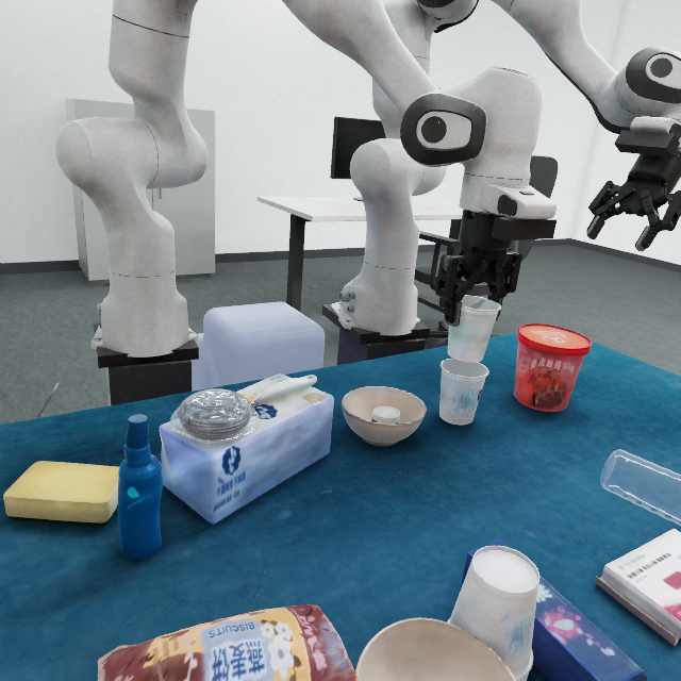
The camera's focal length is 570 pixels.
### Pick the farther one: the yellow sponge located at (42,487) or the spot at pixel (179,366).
spot at pixel (179,366)

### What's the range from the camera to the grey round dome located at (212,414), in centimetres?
60.6

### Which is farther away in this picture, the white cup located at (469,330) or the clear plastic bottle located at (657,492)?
white cup

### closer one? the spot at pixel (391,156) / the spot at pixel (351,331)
spot at pixel (391,156)

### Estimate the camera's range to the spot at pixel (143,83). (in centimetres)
83.5

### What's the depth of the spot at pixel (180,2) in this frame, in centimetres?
80.0

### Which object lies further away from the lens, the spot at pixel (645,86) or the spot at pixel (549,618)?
spot at pixel (645,86)

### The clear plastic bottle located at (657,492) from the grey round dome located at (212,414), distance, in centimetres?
53.1

